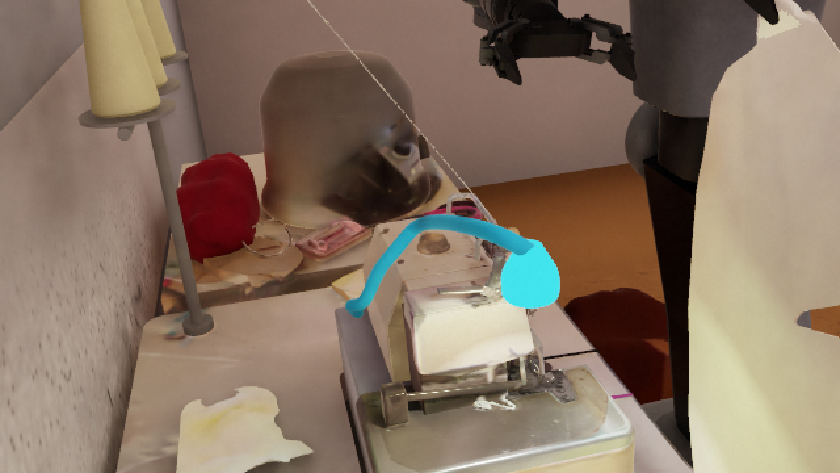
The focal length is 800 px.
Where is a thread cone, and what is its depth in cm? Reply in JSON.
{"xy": [121, 78], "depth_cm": 73.1}
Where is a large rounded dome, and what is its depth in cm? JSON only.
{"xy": [307, 139], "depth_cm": 126.7}
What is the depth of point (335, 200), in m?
1.299
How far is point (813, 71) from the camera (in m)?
0.476
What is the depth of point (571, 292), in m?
2.488
